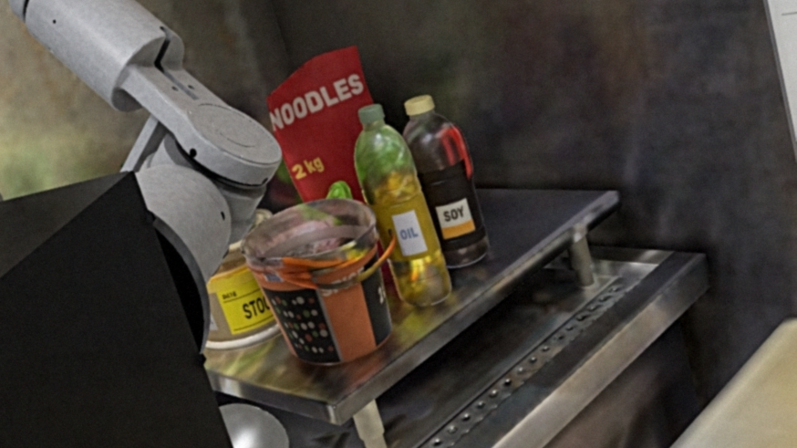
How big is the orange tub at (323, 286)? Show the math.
Real span ≈ 17.7 cm
Opposite edges: (271, 310), (395, 245)
Span in the image = √((395 − 271)² + (310 − 245)²) = 140 px
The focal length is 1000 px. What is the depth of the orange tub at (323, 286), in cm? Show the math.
Depth = focal length × real span ÷ span in the image = 1000 × 17.7 ÷ 140 = 126.4 cm
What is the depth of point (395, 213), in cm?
130.9
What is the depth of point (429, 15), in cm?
170.9
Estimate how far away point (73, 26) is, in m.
0.941
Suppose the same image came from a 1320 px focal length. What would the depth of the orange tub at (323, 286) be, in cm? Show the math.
Depth = focal length × real span ÷ span in the image = 1320 × 17.7 ÷ 140 = 166.9 cm
